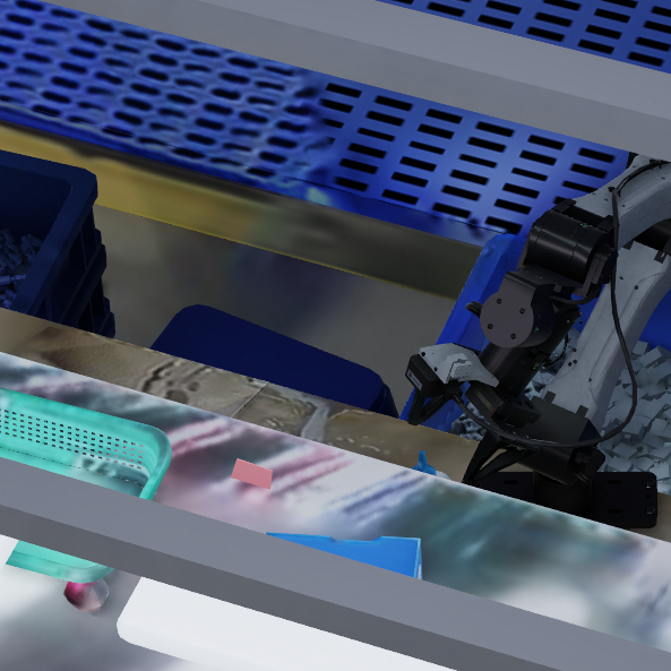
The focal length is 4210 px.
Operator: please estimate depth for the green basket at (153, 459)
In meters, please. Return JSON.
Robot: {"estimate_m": 3.83}
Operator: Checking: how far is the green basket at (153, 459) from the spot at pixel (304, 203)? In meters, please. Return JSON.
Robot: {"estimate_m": 1.99}
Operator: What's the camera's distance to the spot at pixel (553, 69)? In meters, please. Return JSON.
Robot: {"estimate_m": 2.78}
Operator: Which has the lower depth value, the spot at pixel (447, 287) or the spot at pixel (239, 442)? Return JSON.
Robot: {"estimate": "spot at pixel (239, 442)"}
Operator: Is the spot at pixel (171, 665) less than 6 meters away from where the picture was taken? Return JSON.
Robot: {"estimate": true}
